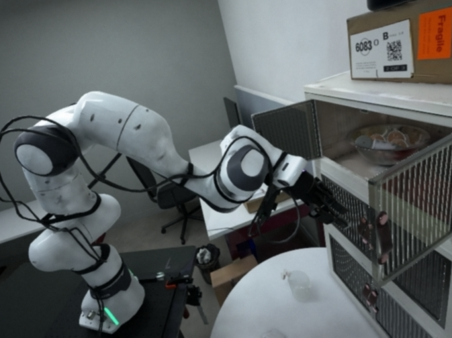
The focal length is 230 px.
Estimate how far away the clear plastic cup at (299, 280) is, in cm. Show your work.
True size ≈ 8.8 cm
Endpoints: (290, 287), (308, 275)
Size in the image = sqrt((308 - 290)^2 + (287 - 275)^2) = 22 px
Depth = focal length * true size / size in the image = 230 * 8.8 / 22 = 92.0 cm
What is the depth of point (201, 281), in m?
2.00
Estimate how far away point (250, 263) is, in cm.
147.3
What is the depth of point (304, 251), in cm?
113.2
